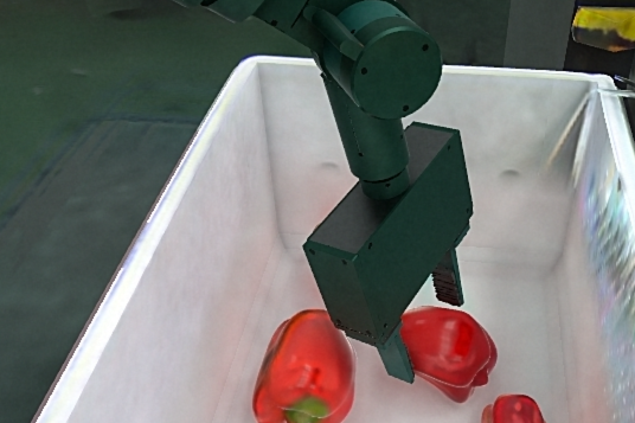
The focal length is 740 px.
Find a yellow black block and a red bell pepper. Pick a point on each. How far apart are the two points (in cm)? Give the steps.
Yellow black block: at (605, 34), depth ≈ 69.7 cm
Red bell pepper: at (464, 347), depth ≈ 61.8 cm
Offset across the image ≈ 30.9 cm
Depth offset = 69.7 - 61.8 = 7.9 cm
Distance = √(offset across the image² + depth offset²) = √(30.9² + 7.9²) = 31.9 cm
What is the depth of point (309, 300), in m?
0.73
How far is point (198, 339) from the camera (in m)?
0.55
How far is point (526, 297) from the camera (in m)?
0.75
